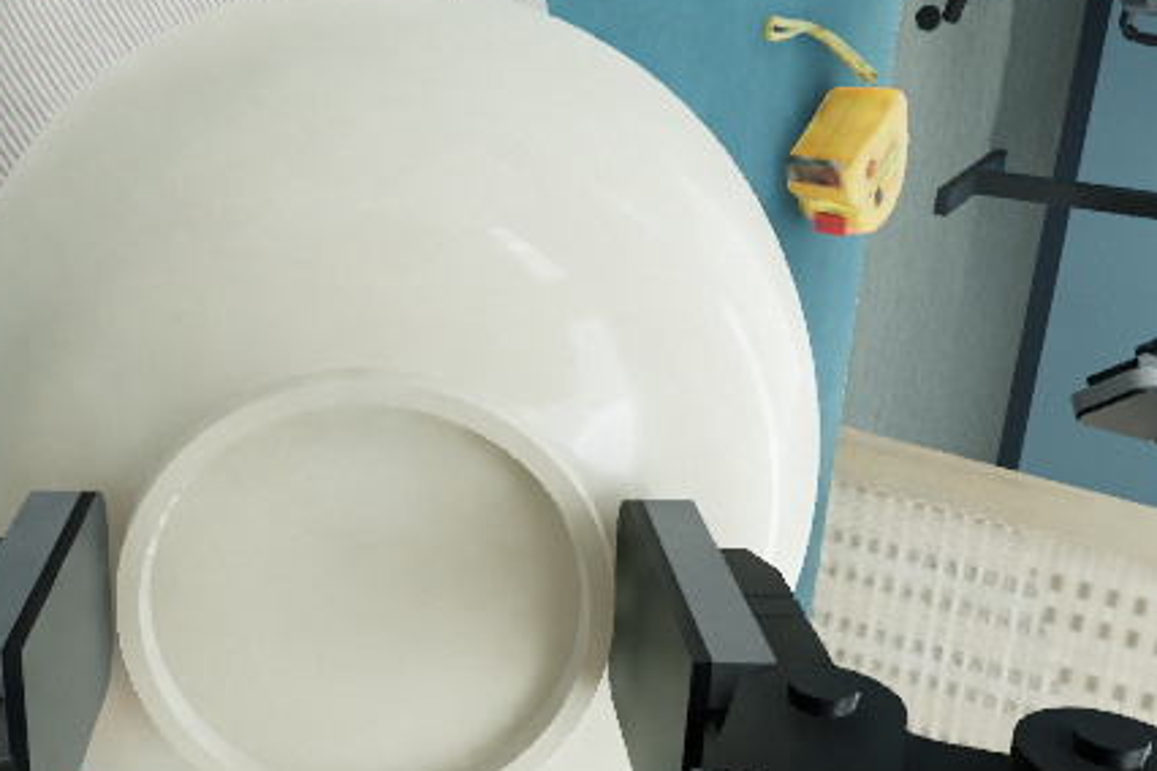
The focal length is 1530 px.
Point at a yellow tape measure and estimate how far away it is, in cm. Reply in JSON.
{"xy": [862, 142], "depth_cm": 73.5}
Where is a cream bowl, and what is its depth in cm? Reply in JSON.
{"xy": [530, 283], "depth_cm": 15.1}
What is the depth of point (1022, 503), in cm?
93.9
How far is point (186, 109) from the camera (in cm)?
16.3
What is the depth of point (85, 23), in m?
0.314
